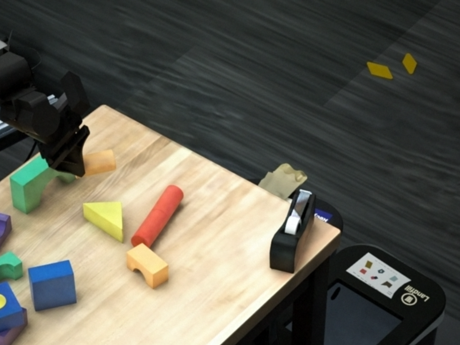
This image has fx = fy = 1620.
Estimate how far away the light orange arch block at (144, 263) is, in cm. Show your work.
Physical size ≈ 8.6 cm
Endpoints: (129, 250), (165, 281)
Size in pixels = √((165 − 129)² + (281 − 250)²) = 48 px
Distance from the camera = focal length × physical size / size in pixels = 1620 × 8.6 / 48 = 290.2 cm
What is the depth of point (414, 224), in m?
4.467
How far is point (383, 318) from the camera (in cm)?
370.9
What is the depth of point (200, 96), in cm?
487.3
